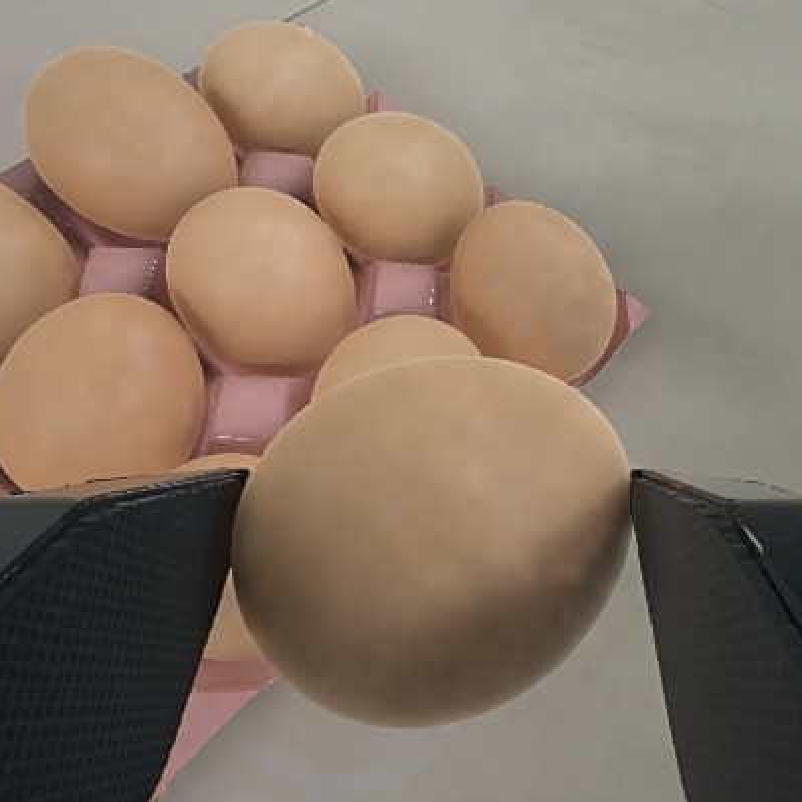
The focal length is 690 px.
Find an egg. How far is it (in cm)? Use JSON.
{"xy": [390, 554], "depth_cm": 6.2}
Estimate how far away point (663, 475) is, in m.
0.073
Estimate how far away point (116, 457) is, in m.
0.142
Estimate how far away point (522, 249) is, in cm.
16.2
